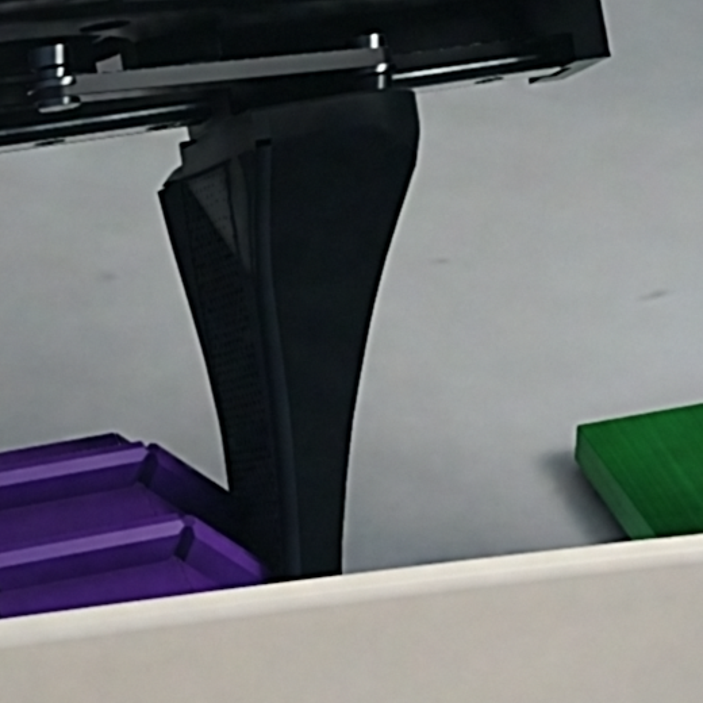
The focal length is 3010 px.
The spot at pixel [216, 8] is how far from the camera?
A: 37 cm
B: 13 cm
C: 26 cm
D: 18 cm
A

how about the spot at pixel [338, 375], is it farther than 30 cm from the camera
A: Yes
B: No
A

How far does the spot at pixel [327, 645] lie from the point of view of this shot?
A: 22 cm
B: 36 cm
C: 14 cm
A

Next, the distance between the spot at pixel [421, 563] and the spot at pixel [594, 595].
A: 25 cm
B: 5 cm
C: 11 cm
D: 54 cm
A

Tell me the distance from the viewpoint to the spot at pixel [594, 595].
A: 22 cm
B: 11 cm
A

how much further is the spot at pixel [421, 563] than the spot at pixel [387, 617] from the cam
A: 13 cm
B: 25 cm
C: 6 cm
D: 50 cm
B

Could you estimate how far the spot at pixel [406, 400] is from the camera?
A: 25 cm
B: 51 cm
B

